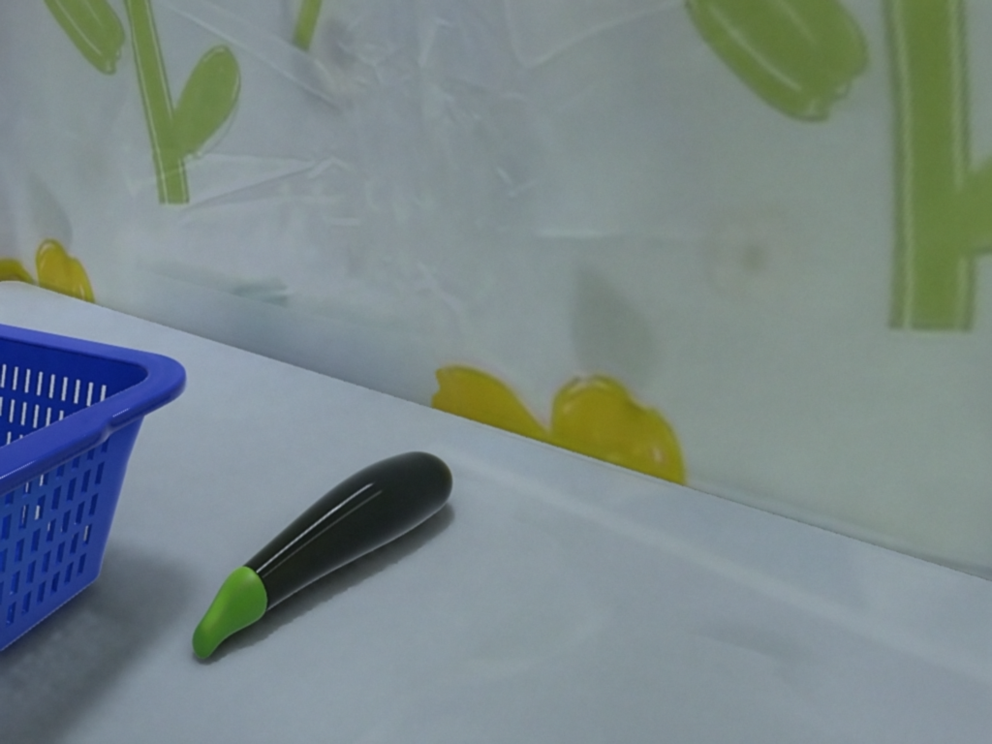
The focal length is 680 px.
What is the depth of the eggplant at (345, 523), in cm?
36.3
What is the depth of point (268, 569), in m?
0.321
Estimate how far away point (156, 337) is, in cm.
67.2
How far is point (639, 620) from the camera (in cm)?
34.7
